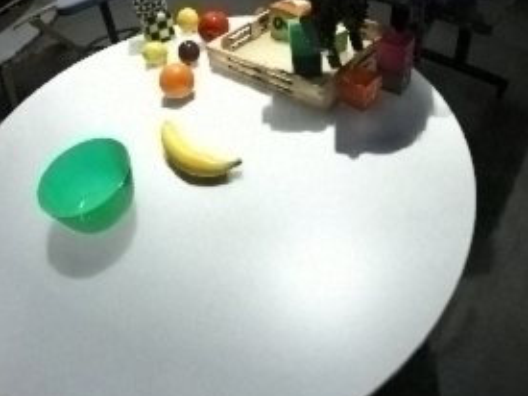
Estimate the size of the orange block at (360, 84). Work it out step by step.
Real span ≈ 8.4 cm
Opposite edges: (360, 65), (360, 111)
Apparent span = 111 - 65 = 46 px
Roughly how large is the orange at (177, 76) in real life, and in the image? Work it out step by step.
Real span ≈ 7.0 cm
Opposite edges: (177, 61), (177, 98)
Apparent span = 98 - 61 = 37 px
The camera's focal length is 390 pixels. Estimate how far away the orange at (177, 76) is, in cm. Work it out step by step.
Depth = focal length * real span / apparent span = 390 * 7.0 / 37 = 73.8 cm
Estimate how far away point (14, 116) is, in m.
0.764
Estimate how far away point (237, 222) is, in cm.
51.7
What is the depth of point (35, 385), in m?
0.339
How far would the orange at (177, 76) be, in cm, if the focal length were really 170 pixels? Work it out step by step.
Depth = focal length * real span / apparent span = 170 * 7.0 / 37 = 32.2 cm
